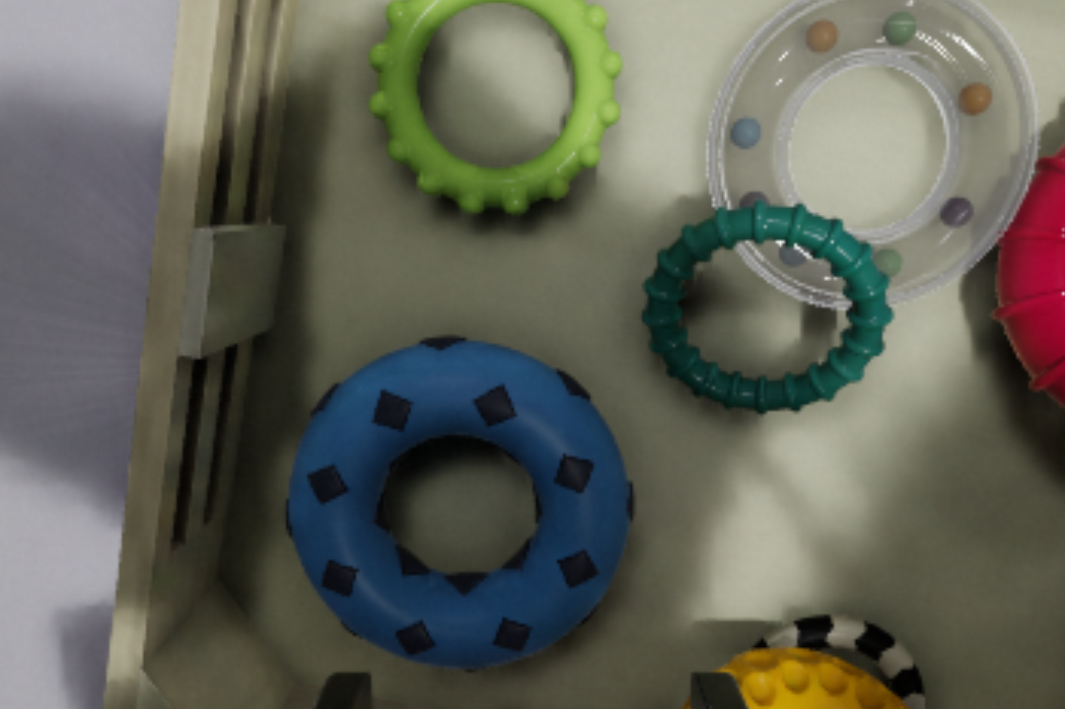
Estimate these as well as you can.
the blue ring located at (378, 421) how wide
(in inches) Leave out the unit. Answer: 3.6
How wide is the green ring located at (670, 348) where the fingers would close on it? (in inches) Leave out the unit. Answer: 2.4
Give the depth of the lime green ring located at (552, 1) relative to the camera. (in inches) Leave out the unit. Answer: 8.1
